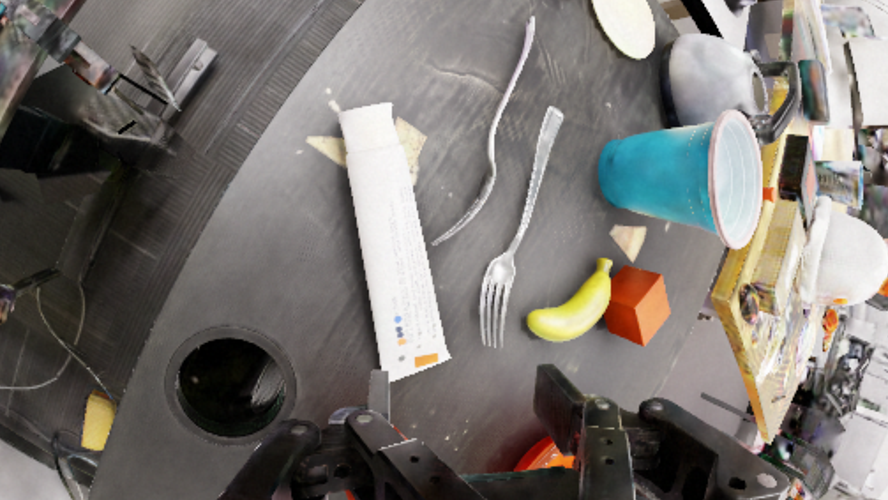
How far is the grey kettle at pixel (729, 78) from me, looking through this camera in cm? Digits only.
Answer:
25.2
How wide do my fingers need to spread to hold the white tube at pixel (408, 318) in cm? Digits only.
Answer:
3.8
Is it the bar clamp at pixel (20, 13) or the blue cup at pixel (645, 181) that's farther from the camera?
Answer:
blue cup
